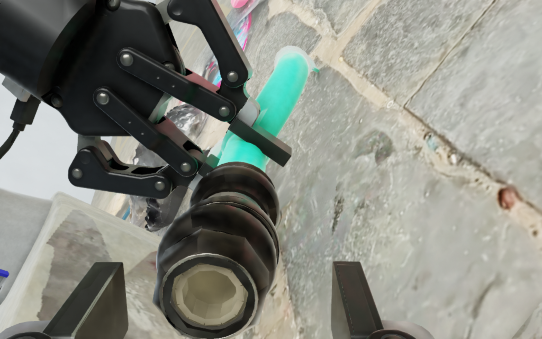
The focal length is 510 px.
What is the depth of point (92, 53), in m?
0.27
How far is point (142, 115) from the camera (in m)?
0.28
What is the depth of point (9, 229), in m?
0.65
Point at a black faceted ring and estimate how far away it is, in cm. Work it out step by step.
Location: (247, 268)
Edges: (157, 275), (265, 297)
Size in pixels = √((265 − 157)² + (297 − 275)²) = 110 px
True size ≈ 3.2 cm
Distance from the camera = focal length × true size ÷ size in pixels = 510 × 3.2 ÷ 110 = 14.8 cm
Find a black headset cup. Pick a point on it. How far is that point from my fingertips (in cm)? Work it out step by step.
Where the fingertips would meet: pixel (229, 282), depth ≈ 15.3 cm
Black headset cup: pixel (264, 192), depth ≈ 20.7 cm
Forward = object depth − fingertip depth = 20.7 − 15.3 = 5.4 cm
Right of the fingertips ≈ 1.0 cm
Down from the fingertips ≈ -2.5 cm
Straight-line distance = √(forward² + right² + down²) = √(5.4² + 1.0² + (-2.5)²) = 6.0 cm
